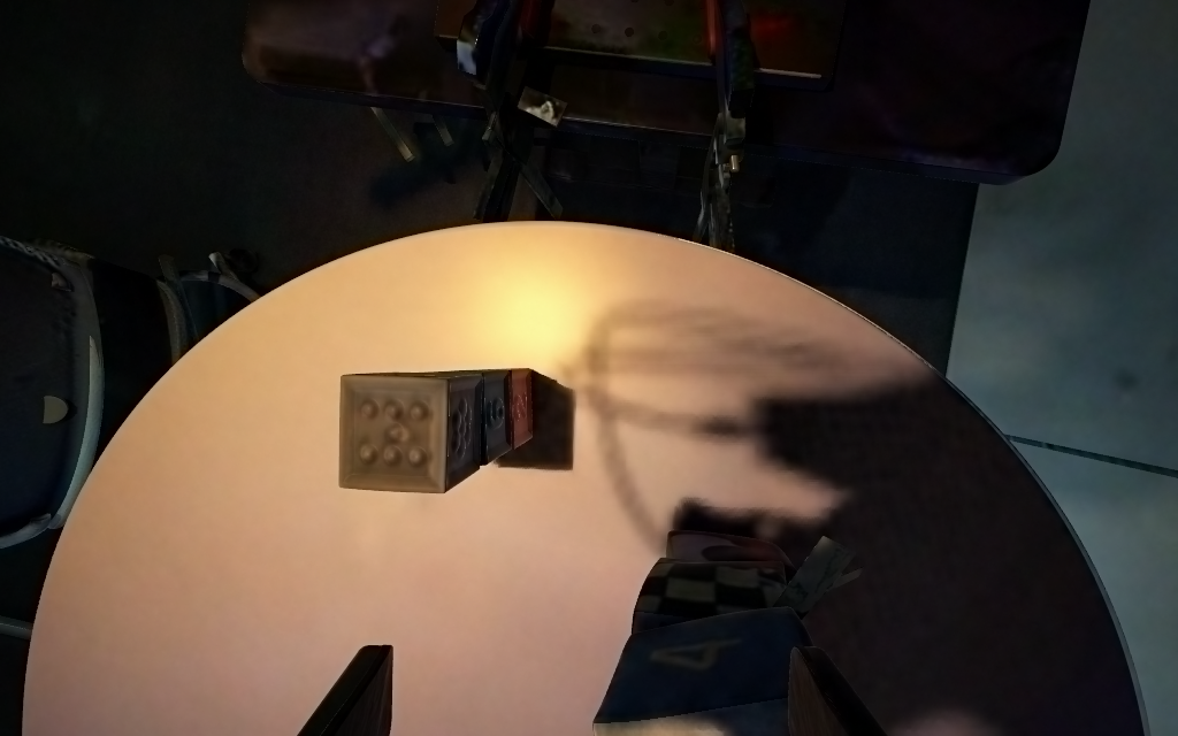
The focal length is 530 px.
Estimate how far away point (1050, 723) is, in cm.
37.5
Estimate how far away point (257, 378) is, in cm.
43.6
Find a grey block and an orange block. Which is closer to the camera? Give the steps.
Grey block: at (375, 430), depth ≈ 25.5 cm
Orange block: at (519, 434), depth ≈ 37.8 cm
Depths: 25.5 < 37.8
Answer: grey block
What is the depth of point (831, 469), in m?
0.386
